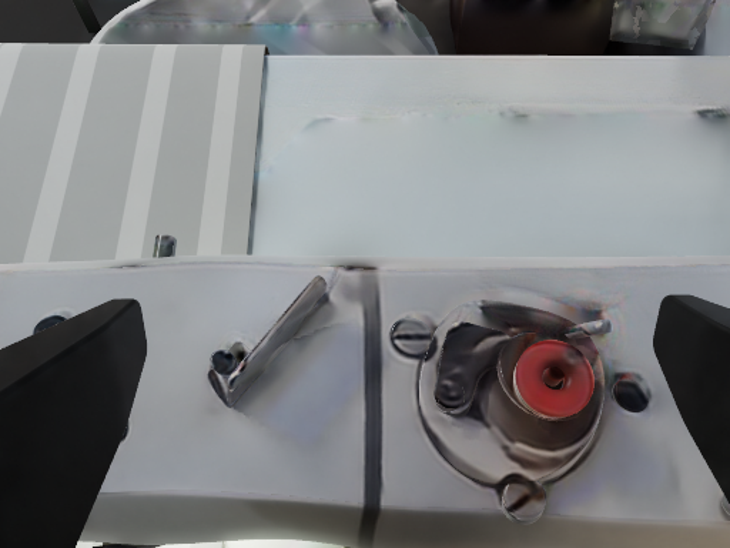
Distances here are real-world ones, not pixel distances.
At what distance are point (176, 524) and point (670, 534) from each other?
0.136m

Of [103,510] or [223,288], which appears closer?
[103,510]

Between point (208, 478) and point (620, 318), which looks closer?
point (208, 478)

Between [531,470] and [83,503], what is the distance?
11.9cm

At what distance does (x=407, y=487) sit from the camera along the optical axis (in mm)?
174

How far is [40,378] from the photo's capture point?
7.7 cm

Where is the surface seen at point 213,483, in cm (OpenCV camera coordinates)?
(-4.1, 5.6, 17.4)

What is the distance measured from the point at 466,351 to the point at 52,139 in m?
0.415

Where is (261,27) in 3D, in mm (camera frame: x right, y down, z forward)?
(-119, -283, 746)

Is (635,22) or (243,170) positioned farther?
(635,22)

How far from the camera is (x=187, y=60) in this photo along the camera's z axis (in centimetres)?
51.6

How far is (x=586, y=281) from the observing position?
20.1 cm

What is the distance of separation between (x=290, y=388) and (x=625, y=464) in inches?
3.71

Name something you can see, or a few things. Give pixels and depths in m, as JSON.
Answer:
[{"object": "red thread spool", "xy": [583, 376], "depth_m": 0.169}]

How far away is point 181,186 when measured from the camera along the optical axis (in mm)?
464

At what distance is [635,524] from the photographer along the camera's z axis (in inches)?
6.84

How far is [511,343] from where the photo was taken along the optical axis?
185 mm

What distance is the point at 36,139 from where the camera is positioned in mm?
480
